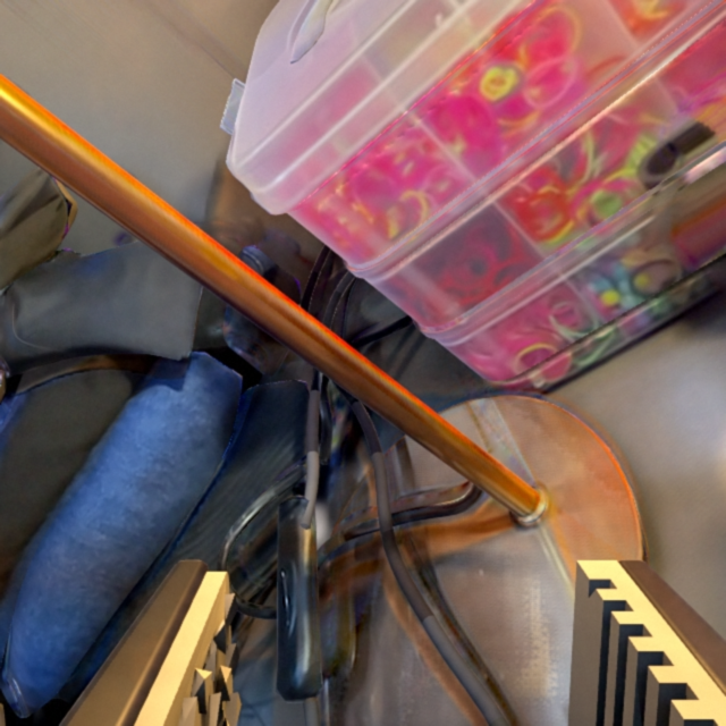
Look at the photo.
pre-approach fingertip alignment for the point at <453, 228>:
2 centimeters right, then 5 centimeters up
fingertip centering move for the point at <320, 72>:
2 centimeters left, then 9 centimeters up
fingers to the black cord located at <377, 456> forward along the gripper's axis:
20 centimeters
the rolled blue jeans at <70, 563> approach depth from the fingertips:
20 centimeters
measured fingertip distance to the point at <369, 394>:
12 centimeters
the rolled blue jeans L/R of the gripper:
left
